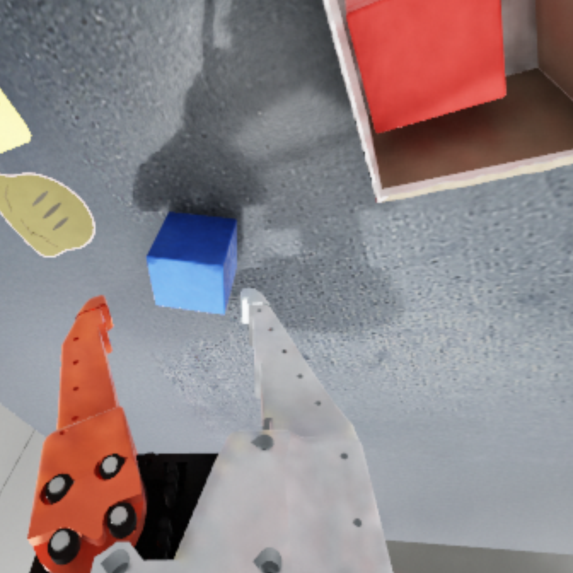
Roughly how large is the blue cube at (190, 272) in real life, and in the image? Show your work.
True size ≈ 3.9 cm
Opposite edges: (186, 308), (197, 215)
Apparent size = √((197 - 186)² + (308 - 215)²) = 94 px
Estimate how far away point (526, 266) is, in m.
0.166
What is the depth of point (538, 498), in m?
0.293
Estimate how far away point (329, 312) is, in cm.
20.4
